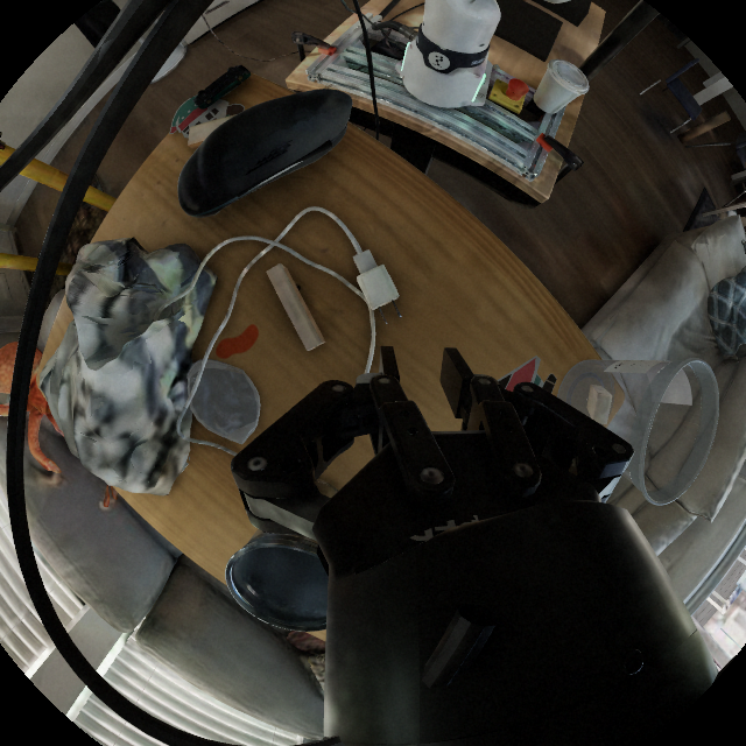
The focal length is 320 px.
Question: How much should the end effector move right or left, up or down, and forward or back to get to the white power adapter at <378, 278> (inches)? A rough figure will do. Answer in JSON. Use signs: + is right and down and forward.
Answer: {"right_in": -1, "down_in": -1, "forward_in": 4}

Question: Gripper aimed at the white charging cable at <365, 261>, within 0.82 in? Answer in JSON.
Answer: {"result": false}

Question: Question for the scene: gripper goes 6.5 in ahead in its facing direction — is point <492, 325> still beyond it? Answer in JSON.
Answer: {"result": false}

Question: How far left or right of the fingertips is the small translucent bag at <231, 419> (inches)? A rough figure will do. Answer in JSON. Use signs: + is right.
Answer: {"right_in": -6}

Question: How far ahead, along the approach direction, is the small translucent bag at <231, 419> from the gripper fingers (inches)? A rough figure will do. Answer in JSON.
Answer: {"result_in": 3}

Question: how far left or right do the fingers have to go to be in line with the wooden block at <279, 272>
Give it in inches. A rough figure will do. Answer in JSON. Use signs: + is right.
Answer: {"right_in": -4}

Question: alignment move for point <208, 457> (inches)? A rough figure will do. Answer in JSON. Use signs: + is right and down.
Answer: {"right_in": -7, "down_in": 5}

